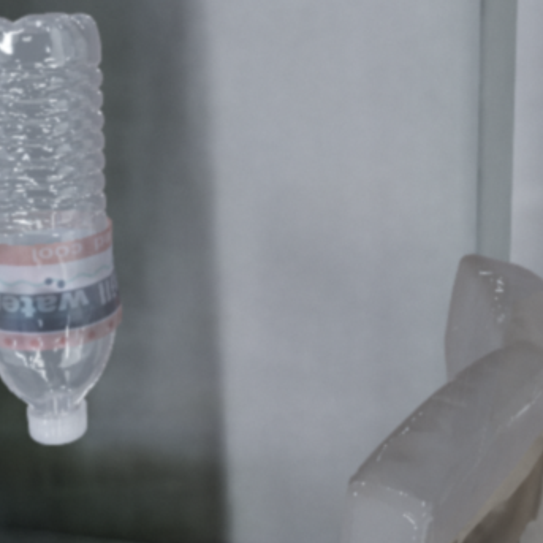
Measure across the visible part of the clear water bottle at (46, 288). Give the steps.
True size ~ 19.7 cm
Edge pixels: (25, 15), (59, 444)
Apparent size = sqrt((59 - 25)**2 + (444 - 15)**2) = 430 px
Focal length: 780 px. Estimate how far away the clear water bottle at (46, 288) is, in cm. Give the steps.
Distance from the camera = focal length * true size / apparent size = 780 * 19.7 / 430 = 35.7 cm
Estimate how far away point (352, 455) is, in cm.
37.7
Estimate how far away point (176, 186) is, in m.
0.374
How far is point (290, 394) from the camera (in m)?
0.380
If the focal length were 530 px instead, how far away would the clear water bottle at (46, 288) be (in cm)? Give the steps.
Distance from the camera = focal length * true size / apparent size = 530 * 19.7 / 430 = 24.3 cm
